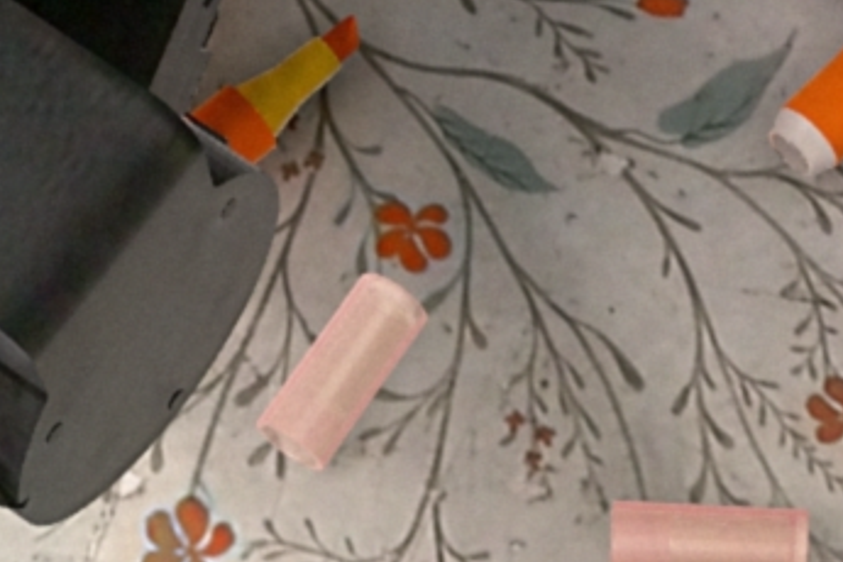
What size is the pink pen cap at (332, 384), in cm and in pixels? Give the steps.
True size ≈ 3.8 cm
Edges: (283, 454), (402, 288)
Size in pixels = √((402 - 283)² + (454 - 288)²) = 204 px
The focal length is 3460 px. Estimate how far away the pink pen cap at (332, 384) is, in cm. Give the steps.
Distance from the camera = focal length × true size / size in pixels = 3460 × 3.8 / 204 = 64.5 cm
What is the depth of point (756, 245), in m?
0.650
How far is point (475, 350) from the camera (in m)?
0.648
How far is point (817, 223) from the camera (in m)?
0.650
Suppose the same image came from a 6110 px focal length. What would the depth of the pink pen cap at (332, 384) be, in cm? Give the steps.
Distance from the camera = focal length × true size / size in pixels = 6110 × 3.8 / 204 = 113.8 cm
